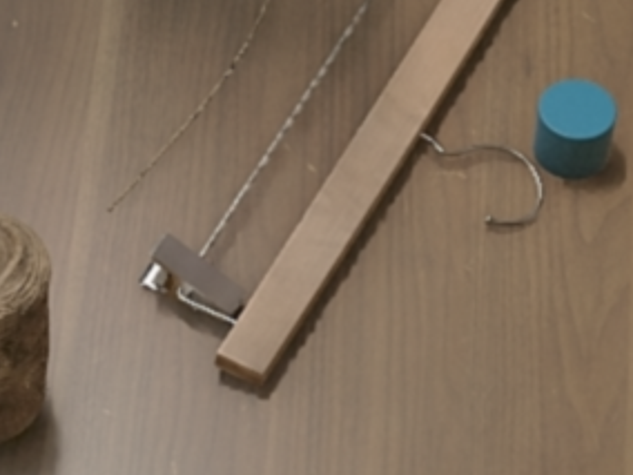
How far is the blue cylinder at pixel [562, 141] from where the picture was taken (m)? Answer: Roughly 2.22 m
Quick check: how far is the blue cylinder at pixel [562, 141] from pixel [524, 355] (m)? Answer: Roughly 0.12 m
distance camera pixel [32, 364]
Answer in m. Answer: Roughly 2.08 m
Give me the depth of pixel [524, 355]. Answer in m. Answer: Roughly 2.17 m
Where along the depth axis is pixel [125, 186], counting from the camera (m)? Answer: Roughly 2.22 m
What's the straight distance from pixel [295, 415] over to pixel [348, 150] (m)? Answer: Roughly 0.16 m
